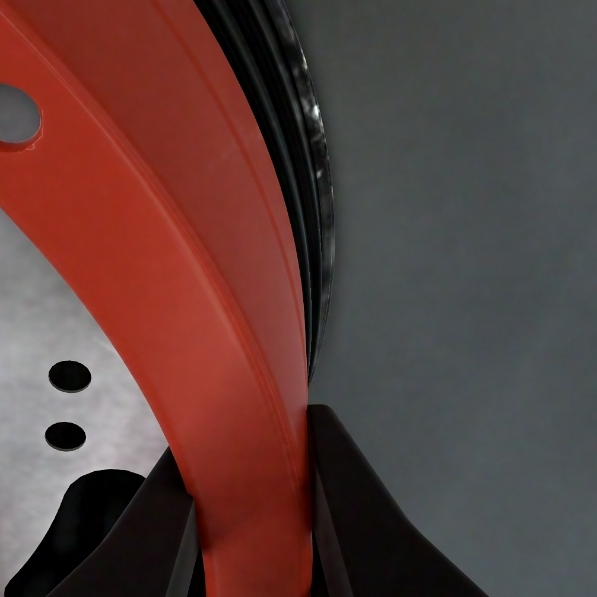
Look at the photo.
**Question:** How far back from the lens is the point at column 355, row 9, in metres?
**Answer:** Depth: 0.139 metres.

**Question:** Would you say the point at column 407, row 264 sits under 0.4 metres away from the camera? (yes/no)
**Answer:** yes

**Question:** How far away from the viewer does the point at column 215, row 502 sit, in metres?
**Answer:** Approximately 0.092 metres.

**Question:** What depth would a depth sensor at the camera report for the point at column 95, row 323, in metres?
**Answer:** Its depth is about 0.129 metres.

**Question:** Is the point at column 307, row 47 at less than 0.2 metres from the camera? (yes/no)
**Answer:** yes

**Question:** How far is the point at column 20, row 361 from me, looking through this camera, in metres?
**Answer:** The camera is 0.131 metres from the point at column 20, row 361.

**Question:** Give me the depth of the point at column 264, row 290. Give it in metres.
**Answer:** The camera is 0.091 metres from the point at column 264, row 290.

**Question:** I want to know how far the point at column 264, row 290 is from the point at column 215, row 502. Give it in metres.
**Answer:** 0.023 metres

